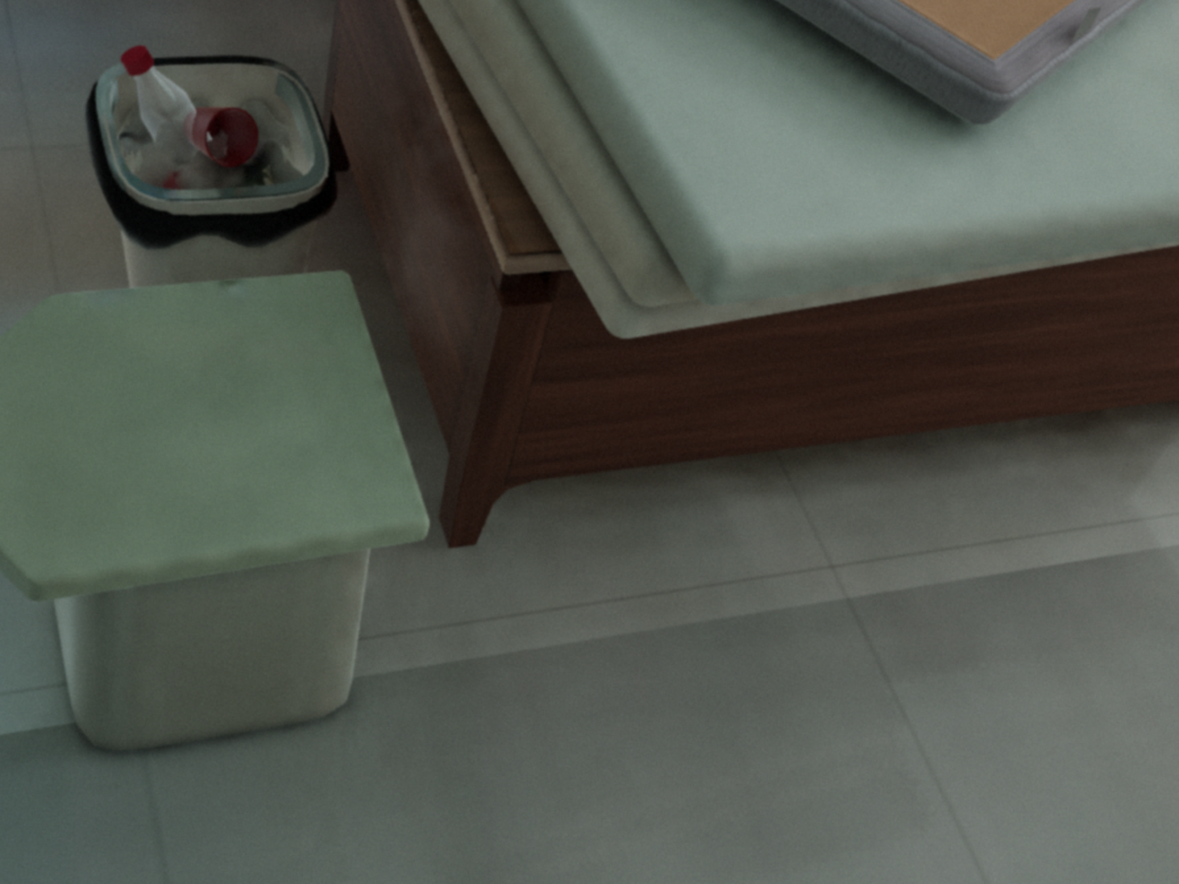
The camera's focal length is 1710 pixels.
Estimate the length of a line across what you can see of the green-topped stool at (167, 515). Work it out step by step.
True span ≈ 44.7 cm
Edges: (95, 291), (238, 732)
Span in pixels = √((238 − 95)² + (732 − 291)²) = 464 px
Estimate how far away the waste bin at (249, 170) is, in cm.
179.0
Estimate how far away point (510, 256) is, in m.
1.529
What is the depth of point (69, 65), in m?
2.287
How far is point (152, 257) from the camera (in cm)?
181.8
